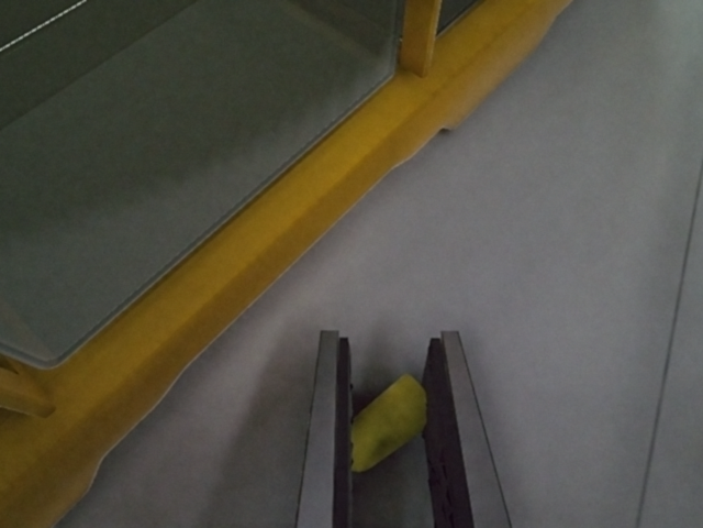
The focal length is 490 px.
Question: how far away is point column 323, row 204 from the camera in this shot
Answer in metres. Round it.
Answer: The camera sees point column 323, row 204 at a depth of 0.12 metres.

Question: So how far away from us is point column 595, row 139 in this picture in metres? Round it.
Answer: Relative to the camera, point column 595, row 139 sits at a depth of 0.16 metres.

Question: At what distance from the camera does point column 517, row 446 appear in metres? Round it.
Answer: Point column 517, row 446 has a depth from the camera of 0.12 metres.

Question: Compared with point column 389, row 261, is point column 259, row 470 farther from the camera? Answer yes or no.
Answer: no

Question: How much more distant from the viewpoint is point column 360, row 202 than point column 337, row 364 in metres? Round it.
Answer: Point column 360, row 202 is more remote from the camera than point column 337, row 364 by 0.05 metres.

